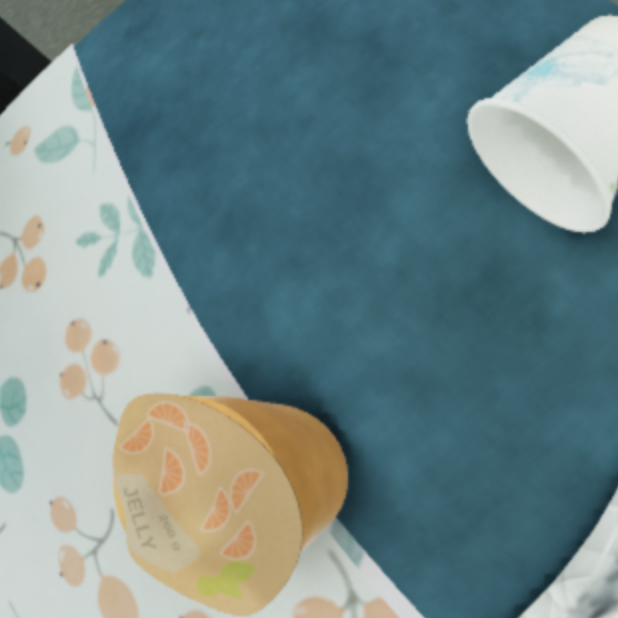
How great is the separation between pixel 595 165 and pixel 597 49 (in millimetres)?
48

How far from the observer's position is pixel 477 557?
0.659ft

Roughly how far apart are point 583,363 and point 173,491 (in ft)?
0.522

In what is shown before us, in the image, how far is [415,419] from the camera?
21.9 cm

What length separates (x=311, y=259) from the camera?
24.8 cm

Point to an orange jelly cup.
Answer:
(213, 505)

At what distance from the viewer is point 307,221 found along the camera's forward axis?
25.2 centimetres

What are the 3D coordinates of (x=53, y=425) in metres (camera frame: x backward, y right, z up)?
(-0.291, -0.144, -0.074)

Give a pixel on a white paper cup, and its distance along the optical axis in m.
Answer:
(595, 127), 0.152 m

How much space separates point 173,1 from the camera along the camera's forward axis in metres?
0.322

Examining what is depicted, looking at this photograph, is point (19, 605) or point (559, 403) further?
point (19, 605)

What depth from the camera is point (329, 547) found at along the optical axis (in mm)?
223

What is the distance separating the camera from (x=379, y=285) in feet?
0.768

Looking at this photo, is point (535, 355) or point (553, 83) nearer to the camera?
point (553, 83)

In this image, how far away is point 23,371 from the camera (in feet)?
1.007

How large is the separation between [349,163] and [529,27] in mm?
113

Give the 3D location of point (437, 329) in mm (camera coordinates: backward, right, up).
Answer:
(-221, 51, -9)

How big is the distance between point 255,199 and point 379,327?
0.089 metres
